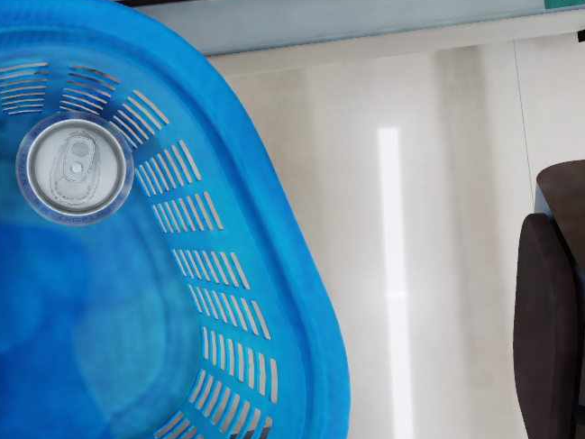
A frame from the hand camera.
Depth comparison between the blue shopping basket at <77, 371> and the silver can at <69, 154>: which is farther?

The blue shopping basket

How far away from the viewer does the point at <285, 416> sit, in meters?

0.520 m

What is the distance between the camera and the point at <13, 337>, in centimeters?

68.4 cm

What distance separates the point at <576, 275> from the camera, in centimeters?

11.3 cm

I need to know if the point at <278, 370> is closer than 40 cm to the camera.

No

